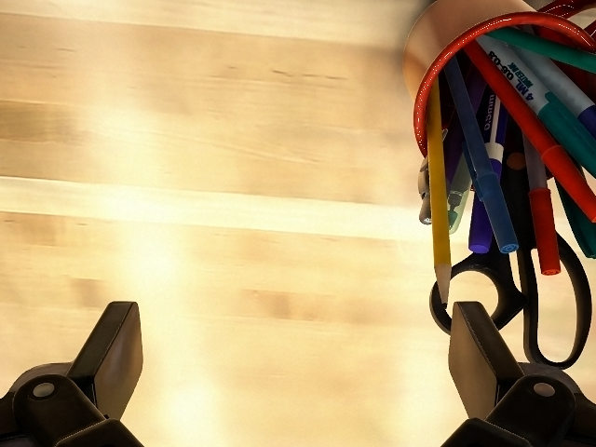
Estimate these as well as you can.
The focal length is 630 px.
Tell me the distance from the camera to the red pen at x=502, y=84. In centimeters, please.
31 cm

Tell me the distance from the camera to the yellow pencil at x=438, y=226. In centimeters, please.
27 cm

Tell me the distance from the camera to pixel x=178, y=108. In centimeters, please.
38 cm

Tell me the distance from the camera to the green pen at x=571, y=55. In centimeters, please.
28 cm

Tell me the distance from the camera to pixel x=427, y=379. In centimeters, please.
51 cm

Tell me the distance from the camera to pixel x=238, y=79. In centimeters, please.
38 cm

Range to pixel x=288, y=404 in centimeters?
52 cm

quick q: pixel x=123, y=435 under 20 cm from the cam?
yes

